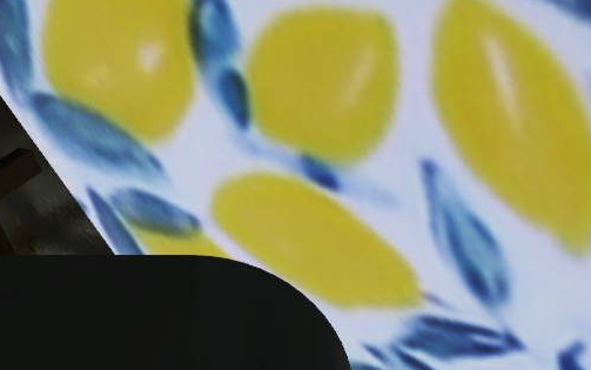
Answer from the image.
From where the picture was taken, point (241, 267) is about 46 millimetres away.
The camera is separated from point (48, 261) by 46 millimetres.
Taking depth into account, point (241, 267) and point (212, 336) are 6 millimetres apart.
